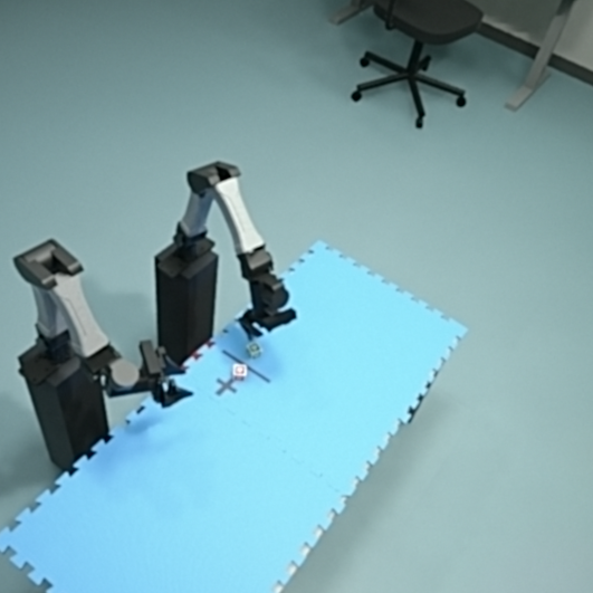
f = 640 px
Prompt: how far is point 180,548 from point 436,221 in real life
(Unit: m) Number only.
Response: 2.1

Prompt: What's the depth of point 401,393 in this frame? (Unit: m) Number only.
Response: 1.8

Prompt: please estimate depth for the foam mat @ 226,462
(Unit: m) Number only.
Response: 1.6

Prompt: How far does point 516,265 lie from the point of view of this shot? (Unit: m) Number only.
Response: 3.0

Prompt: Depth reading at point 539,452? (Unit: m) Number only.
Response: 2.3

